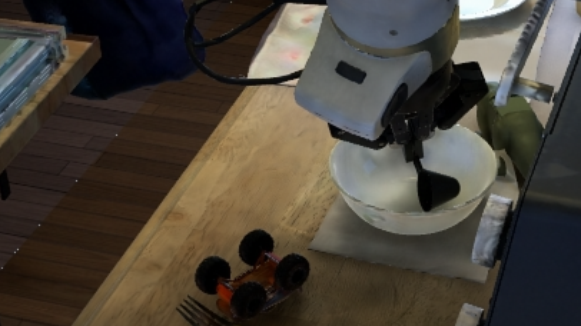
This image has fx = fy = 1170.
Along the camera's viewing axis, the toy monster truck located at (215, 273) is 85 cm out.
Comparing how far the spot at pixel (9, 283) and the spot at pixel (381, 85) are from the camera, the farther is the spot at pixel (9, 283).
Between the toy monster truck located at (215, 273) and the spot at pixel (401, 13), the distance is 25 cm.
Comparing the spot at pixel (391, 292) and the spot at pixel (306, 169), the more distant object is the spot at pixel (306, 169).
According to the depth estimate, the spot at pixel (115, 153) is 272 cm from the camera.
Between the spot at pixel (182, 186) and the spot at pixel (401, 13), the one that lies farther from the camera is the spot at pixel (182, 186).
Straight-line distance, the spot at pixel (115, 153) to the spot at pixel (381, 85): 201 cm.
